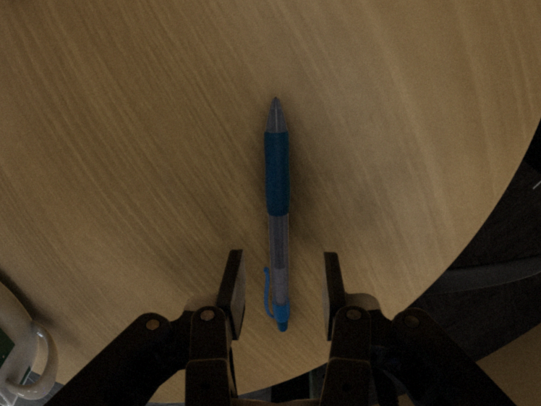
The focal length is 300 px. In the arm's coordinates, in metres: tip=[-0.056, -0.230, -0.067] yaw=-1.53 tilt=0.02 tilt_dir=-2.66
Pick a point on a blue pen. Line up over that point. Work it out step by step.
Blue pen: at (280, 294)
Spot straight below the gripper: (284, 255)
Offset right in the image ≈ -0.003 m
Offset up in the image ≈ -0.026 m
Image right, in the arm's axes = (cos(yaw), sin(yaw)) = (cos(-1.53), sin(-1.53)) = (0.041, -0.999)
Image up, in the arm's axes = (-sin(yaw), cos(yaw)) = (0.999, 0.041)
Move = offset right * image right + offset up * image up = -0.003 * (0.041, -0.999) + (-0.026) * (0.999, 0.041) = (-0.026, 0.002) m
New position = tip + move = (-0.056, -0.230) + (-0.026, 0.002) = (-0.082, -0.228) m
Distance to move = sqrt((-0.026)^2 + 0.002^2) = 0.026 m
Lined up already (within 0.02 m)? 0.026 >= 0.02, so no
